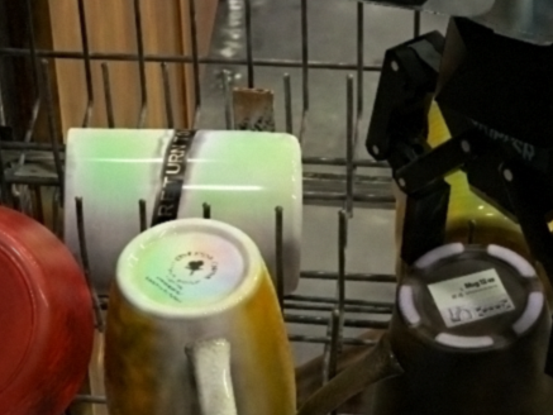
Estimate the camera's range to the dark brown mug at (459, 323).
A) 947 mm B) 471 mm
A
How far is the yellow mug at (166, 332) from where the picture was taken?
A) 944 mm B) 1654 mm C) 2897 mm
A
What is the depth value of the spot at pixel (220, 124)?
A) 446 mm B) 758 mm C) 2189 mm D) 1288 mm
C
